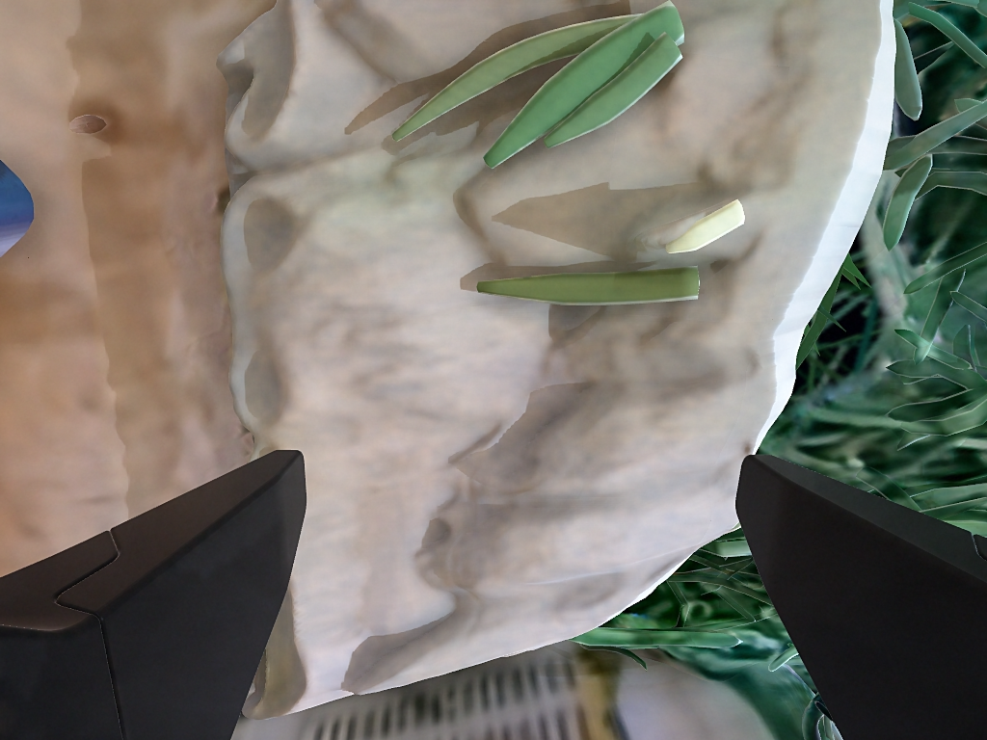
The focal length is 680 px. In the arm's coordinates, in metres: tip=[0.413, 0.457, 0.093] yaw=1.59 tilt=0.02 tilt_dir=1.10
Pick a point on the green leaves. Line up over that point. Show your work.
Green leaves: pixel (974, 178)
Going straight down, the gripper lands at: (503, 375)
Offset right in the picture ~ 0.194 m
Offset up in the picture ~ 0.040 m
Picture right, in the arm's axes = (cos(yaw), sin(yaw)) = (cos(1.59), sin(1.59)) = (-0.019, 1.000)
Picture up, in the arm's axes = (-sin(yaw), cos(yaw)) = (-1.000, -0.019)
Move = offset right * picture right + offset up * picture up = 0.194 * (-0.019, 1.000) + 0.040 * (-1.000, -0.019) = (-0.044, 0.193) m
Goal = tip + move = (0.413, 0.457) + (-0.044, 0.193) = (0.369, 0.650) m
Distance to move = sqrt((-0.044)**2 + 0.193**2) = 0.198 m
Lined up before the move (within 0.02 m)? 0.198 >= 0.02, so no
